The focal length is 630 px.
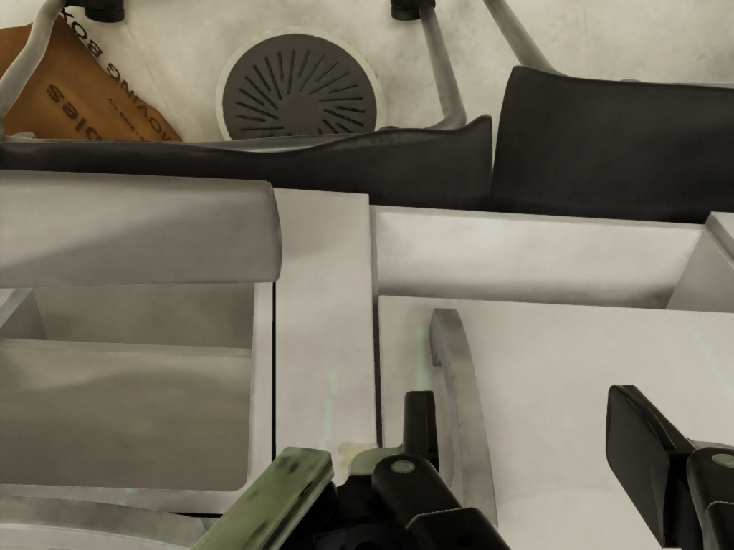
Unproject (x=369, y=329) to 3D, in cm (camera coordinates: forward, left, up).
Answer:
(33.2, -0.1, -2.8)

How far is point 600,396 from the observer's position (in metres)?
0.306

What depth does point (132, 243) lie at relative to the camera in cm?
28.8

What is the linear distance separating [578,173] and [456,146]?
0.098 metres

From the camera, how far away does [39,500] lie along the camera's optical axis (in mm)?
210

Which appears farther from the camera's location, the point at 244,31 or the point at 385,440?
the point at 244,31

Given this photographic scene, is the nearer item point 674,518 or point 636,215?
point 674,518

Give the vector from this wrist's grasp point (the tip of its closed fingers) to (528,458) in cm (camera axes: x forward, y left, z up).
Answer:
(10.7, -3.1, -4.2)

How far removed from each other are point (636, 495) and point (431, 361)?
176mm

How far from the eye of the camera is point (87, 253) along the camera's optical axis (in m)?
0.291

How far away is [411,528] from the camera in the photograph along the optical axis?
3.78 inches

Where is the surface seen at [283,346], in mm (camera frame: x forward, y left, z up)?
(317, 42, -36)

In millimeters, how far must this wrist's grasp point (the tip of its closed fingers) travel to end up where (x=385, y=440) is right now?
119

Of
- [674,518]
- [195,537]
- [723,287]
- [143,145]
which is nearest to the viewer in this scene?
[674,518]

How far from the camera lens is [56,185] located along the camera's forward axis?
10.71 inches

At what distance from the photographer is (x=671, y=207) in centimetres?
50.7

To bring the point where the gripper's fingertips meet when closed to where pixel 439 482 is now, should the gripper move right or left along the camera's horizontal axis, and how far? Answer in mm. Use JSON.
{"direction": "left", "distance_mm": 26}

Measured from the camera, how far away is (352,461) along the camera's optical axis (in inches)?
5.26

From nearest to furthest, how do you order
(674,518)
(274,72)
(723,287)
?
(674,518) < (723,287) < (274,72)

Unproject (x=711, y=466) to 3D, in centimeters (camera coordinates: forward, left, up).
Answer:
(11.5, -6.3, -3.5)

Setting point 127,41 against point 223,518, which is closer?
point 223,518

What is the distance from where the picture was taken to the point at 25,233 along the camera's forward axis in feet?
0.936

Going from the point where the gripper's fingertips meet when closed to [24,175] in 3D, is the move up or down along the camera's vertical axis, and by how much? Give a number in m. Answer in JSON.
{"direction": "up", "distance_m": 0.081}

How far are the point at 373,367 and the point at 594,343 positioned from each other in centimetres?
12.1

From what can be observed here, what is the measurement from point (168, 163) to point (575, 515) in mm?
386

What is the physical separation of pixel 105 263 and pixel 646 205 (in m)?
0.408

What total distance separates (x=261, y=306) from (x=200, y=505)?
0.119m
